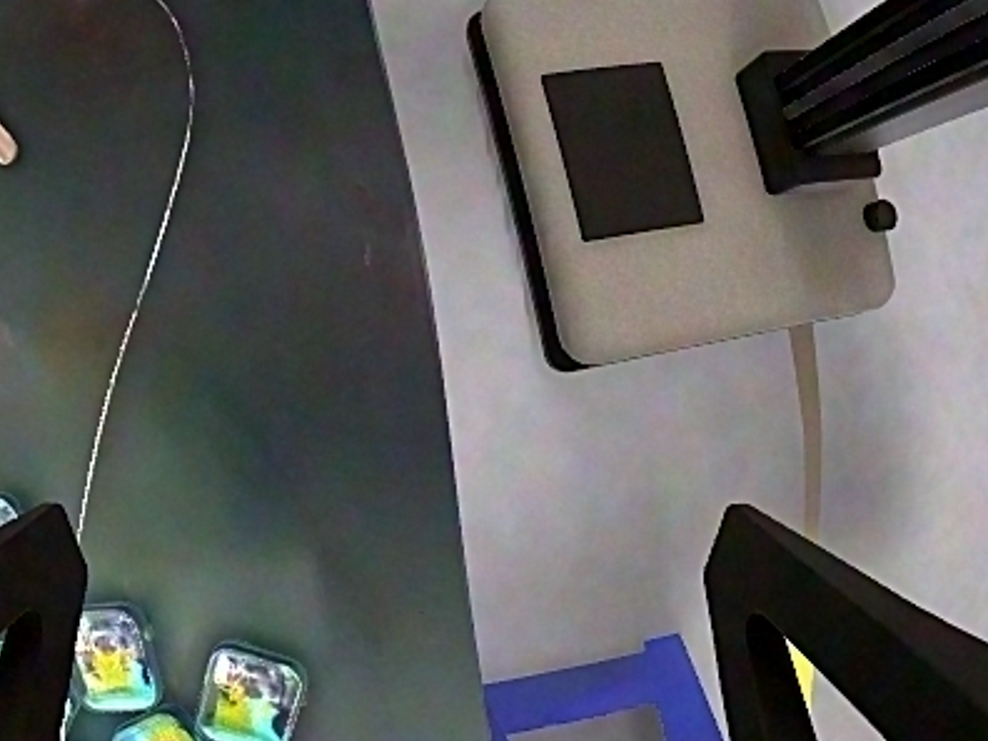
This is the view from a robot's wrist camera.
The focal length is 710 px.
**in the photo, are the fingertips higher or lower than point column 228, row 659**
higher

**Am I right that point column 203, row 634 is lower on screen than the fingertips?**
yes

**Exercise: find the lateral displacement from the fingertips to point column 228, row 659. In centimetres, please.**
left by 6.4 cm

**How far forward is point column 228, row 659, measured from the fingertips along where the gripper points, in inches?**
3.3 in

